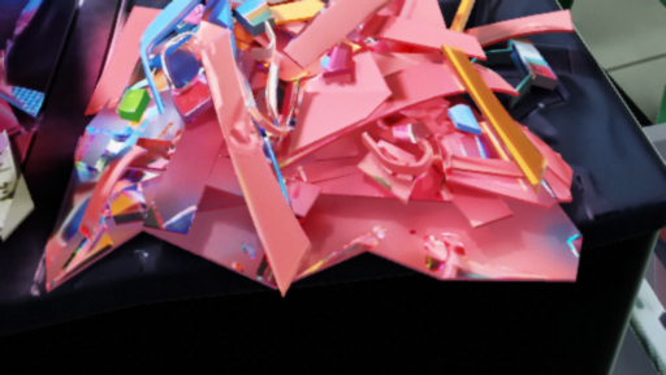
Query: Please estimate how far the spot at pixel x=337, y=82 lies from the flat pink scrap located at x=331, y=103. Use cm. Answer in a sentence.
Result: Measured in 3D, the distance from the spot at pixel x=337, y=82 to the flat pink scrap located at x=331, y=103 is 2.0 cm.
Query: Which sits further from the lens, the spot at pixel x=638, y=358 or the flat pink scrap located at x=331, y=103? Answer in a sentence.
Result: Comparing how far the flat pink scrap located at x=331, y=103 and the spot at pixel x=638, y=358 are from the camera, the farther is the spot at pixel x=638, y=358.
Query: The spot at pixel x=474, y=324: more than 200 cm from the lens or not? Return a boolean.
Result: False
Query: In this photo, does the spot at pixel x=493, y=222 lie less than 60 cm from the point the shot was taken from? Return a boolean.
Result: False
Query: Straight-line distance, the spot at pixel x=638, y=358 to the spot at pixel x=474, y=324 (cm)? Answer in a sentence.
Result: The 3D distance between the spot at pixel x=638, y=358 and the spot at pixel x=474, y=324 comes to 34.8 cm.
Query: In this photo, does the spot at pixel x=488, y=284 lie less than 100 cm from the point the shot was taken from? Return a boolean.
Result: True
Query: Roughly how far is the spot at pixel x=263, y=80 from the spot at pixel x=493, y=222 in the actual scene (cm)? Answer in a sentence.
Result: Between the spot at pixel x=263, y=80 and the spot at pixel x=493, y=222, the distance is 18.0 cm.
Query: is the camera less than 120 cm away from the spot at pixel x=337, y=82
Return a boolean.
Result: True
